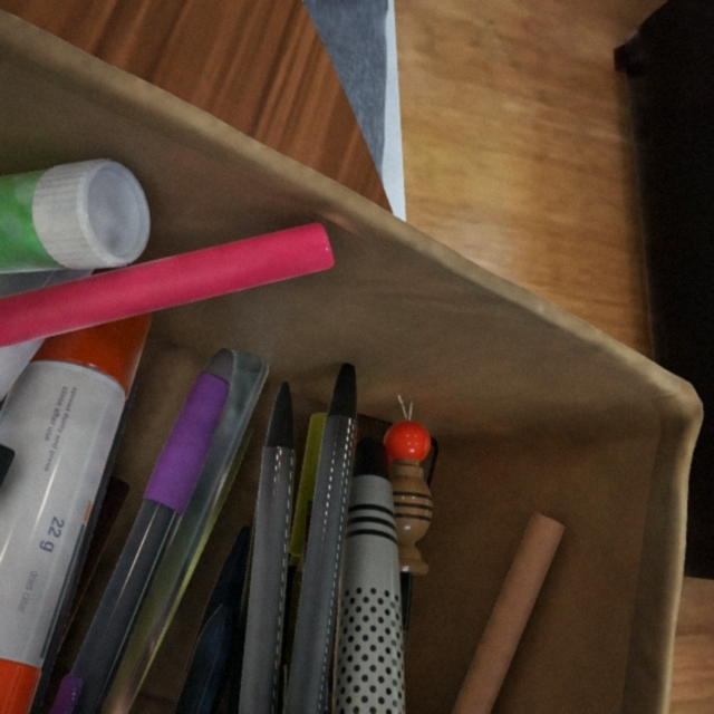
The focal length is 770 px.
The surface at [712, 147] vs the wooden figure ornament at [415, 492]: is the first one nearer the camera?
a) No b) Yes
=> a
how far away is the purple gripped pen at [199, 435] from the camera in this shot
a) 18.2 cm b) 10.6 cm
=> a
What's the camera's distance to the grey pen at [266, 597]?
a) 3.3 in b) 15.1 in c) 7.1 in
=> c
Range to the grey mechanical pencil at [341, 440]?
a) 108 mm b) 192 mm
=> b
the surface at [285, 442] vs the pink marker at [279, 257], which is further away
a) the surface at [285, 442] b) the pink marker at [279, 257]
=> a
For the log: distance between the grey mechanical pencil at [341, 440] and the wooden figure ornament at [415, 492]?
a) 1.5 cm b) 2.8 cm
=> b
